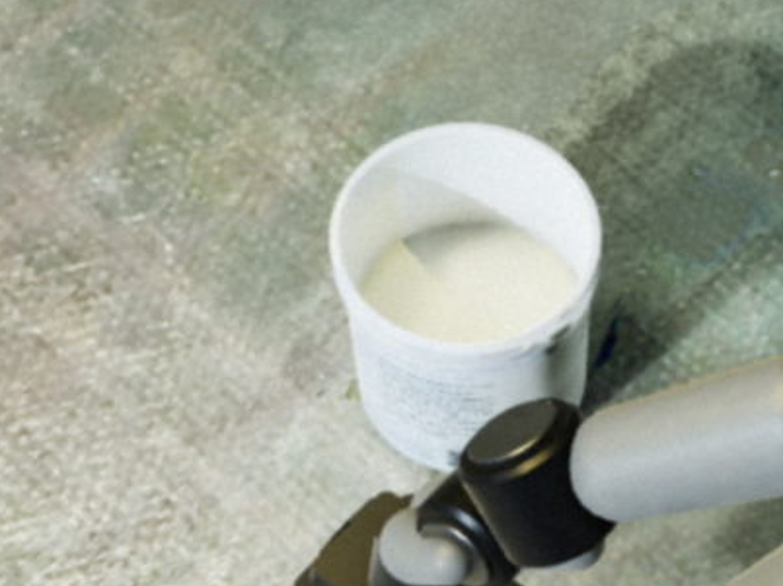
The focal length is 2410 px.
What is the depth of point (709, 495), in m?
1.072
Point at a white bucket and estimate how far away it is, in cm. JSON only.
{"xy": [499, 331], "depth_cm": 153.3}
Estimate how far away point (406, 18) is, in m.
1.721
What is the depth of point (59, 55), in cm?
169.0
